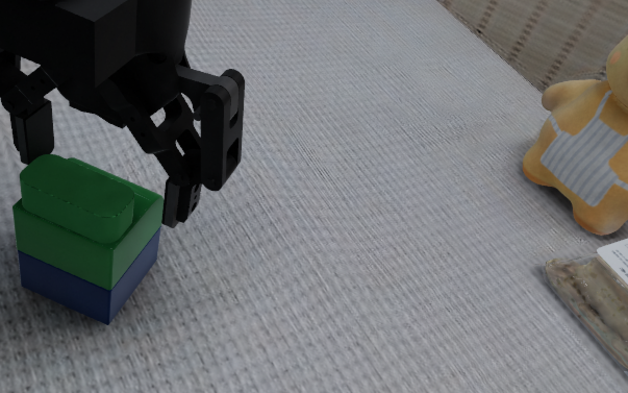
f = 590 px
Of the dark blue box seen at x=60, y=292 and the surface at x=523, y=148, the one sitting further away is the surface at x=523, y=148.
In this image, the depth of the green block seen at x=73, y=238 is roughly 32.9 cm.
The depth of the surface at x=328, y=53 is 69.6 cm.
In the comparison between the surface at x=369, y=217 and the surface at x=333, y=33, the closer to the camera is the surface at x=369, y=217.
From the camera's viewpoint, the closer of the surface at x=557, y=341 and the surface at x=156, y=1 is the surface at x=156, y=1.
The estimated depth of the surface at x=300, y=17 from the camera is 74.3 cm.
